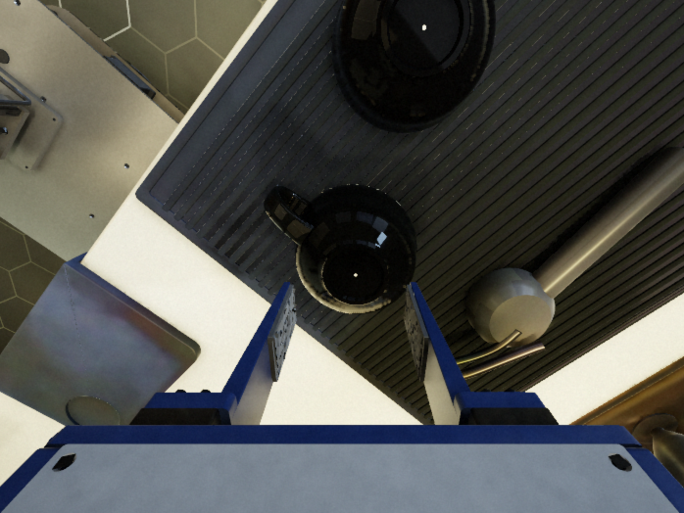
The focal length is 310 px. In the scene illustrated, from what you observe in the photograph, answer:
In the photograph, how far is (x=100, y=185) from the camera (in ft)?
2.642

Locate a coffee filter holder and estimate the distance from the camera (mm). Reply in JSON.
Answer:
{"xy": [515, 294], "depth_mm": 252}

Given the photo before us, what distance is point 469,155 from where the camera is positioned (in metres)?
0.241

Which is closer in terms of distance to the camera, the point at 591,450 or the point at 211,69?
the point at 591,450

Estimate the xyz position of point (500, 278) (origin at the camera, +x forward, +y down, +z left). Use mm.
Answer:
(264, 20, -138)

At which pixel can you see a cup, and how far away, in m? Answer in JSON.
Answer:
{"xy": [361, 267], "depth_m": 0.212}

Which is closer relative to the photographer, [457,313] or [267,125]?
[267,125]

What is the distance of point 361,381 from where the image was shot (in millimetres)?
344

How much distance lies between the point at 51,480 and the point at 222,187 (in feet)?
0.709

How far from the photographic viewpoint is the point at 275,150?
247 millimetres

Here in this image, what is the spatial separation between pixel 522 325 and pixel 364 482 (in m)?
0.241

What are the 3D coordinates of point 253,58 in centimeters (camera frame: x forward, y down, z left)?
(22.5, -14.1, 6.2)

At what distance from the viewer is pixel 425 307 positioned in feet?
0.505

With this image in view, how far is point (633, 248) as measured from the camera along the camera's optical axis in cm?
26.5

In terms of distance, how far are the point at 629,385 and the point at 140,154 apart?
0.991 m

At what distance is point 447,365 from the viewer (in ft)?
0.381

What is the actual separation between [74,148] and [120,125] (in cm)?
13.2

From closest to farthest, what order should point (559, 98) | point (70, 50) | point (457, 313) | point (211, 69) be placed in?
point (559, 98), point (457, 313), point (70, 50), point (211, 69)

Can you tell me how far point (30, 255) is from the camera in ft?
4.305
